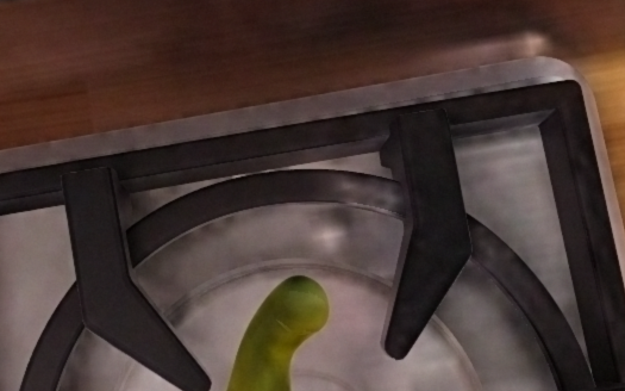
Query: Say which is more distant from the camera: pixel (x=289, y=353) or pixel (x=612, y=329).
Result: Pixel (x=612, y=329).
Query: Is pixel (x=214, y=224) less than 40 centimetres from the camera?
Result: Yes.
Query: Camera-to-pixel (x=517, y=188) range?
Result: 20.2 centimetres.
Query: Straight-line distance, pixel (x=517, y=188) to pixel (x=305, y=124)?
Result: 4.8 centimetres.
